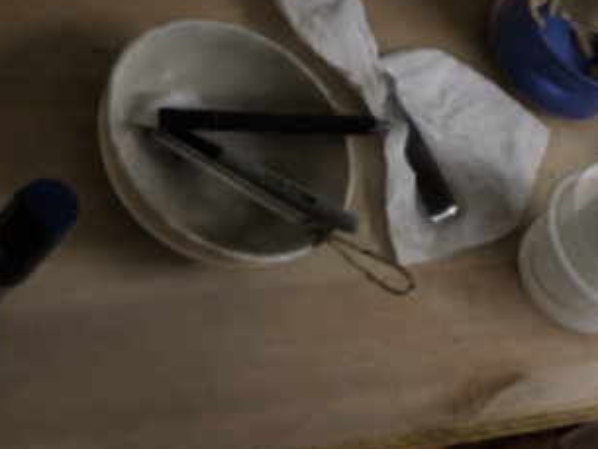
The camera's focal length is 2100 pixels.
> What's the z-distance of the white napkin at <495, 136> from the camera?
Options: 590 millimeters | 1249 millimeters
1249 millimeters
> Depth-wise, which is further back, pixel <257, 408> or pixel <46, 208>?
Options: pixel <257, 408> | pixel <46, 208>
pixel <257, 408>
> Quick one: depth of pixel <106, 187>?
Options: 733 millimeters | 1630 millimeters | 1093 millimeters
1093 millimeters
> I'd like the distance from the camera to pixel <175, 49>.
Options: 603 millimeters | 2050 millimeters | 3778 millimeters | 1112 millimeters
1112 millimeters
